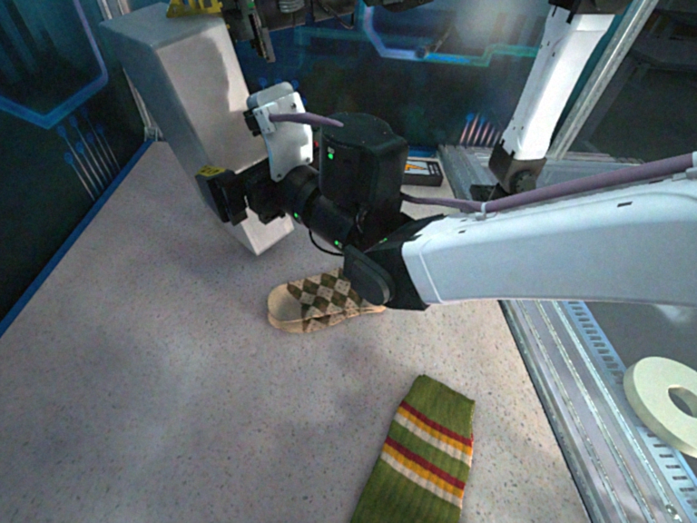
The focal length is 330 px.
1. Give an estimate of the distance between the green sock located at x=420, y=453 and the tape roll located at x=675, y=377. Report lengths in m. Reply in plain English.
Close to 0.374 meters.
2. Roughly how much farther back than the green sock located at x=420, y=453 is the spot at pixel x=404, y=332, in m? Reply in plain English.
About 0.118 meters.
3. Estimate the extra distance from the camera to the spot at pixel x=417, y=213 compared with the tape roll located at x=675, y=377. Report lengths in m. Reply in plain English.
Depth difference is 0.236 meters.
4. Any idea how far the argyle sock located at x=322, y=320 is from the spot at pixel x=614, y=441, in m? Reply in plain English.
Looks like 0.394 meters.
